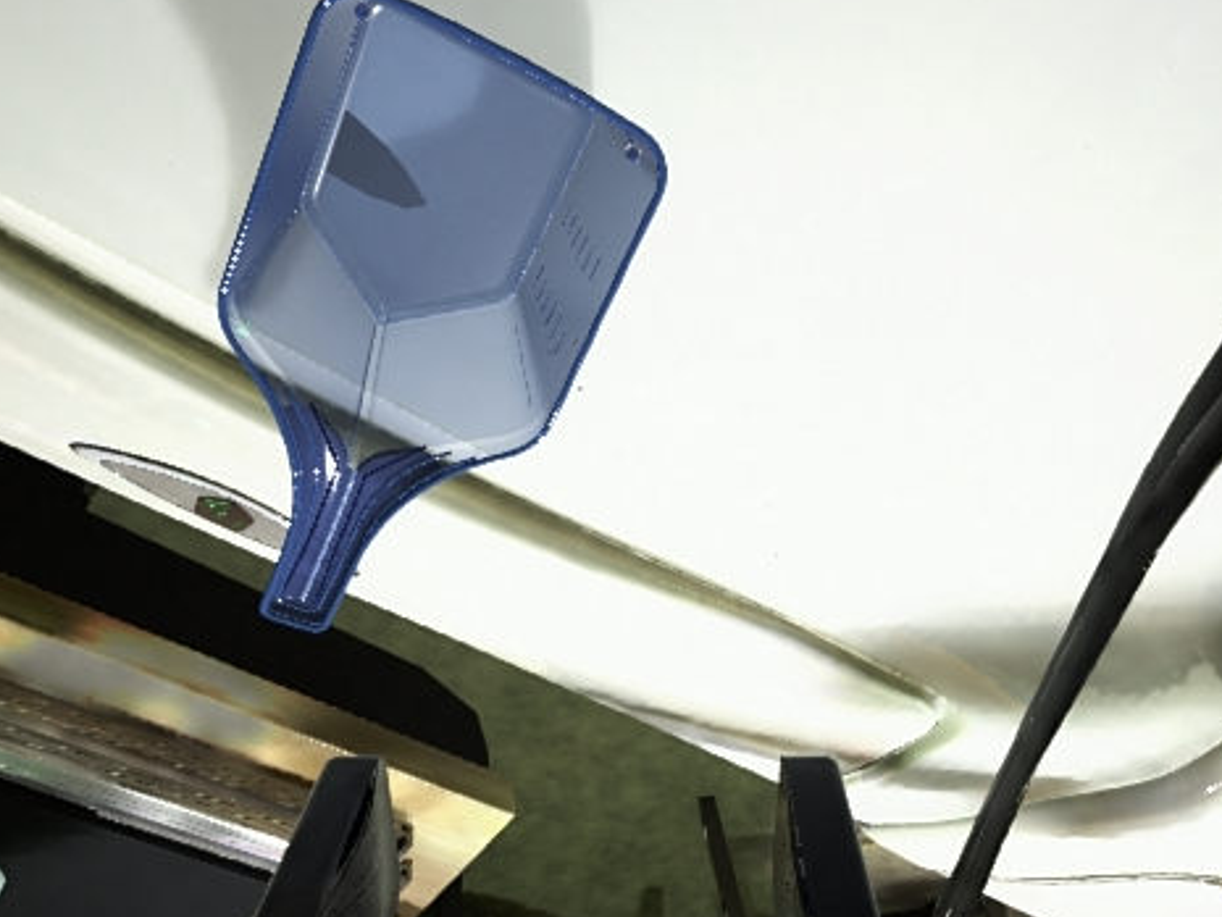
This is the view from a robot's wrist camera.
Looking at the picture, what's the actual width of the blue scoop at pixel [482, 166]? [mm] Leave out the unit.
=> 67
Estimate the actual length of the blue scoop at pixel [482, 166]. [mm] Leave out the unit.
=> 111
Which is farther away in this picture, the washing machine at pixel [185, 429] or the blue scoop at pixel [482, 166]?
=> washing machine
